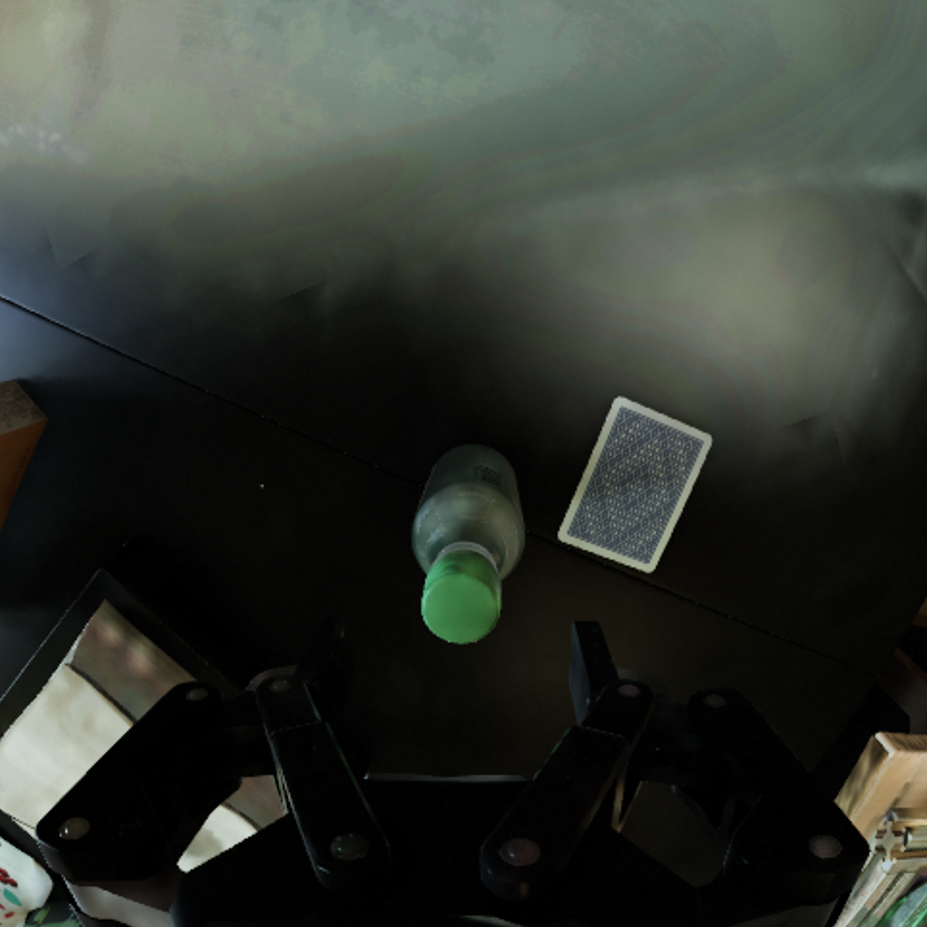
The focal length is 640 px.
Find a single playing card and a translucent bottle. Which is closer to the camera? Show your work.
Single playing card: pixel (629, 458), depth ≈ 35.3 cm
Translucent bottle: pixel (462, 477), depth ≈ 26.8 cm
Comparison: 26.8 < 35.3
Closer to the camera: translucent bottle
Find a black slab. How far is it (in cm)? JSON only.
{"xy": [187, 631], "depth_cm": 35.0}
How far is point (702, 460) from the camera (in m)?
0.354
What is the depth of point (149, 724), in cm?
11.3
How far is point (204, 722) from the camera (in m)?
0.121
